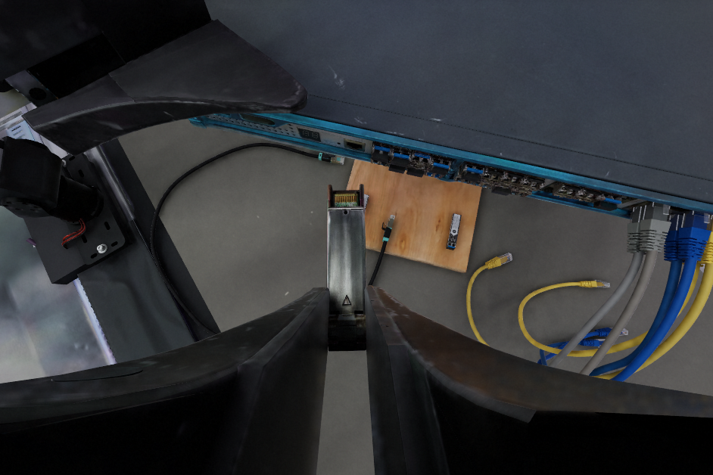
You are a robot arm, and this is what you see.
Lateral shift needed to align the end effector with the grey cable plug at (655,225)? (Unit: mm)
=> I'd say 213 millimeters to the right.
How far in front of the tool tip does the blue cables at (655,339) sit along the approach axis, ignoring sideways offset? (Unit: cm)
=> 5.3 centimeters or so.
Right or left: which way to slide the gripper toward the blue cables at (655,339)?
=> That's right.
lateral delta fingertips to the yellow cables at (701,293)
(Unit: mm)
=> Just about 248 millimeters to the right.
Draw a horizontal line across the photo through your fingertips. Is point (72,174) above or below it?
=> Point (72,174) appears above the fingertips in the photo.
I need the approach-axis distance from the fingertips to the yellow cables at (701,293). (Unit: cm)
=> Roughly 7.0 centimeters ahead of the tips.
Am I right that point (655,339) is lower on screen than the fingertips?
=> Yes.
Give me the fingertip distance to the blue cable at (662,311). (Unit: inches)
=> About 10.3 inches straight-line.
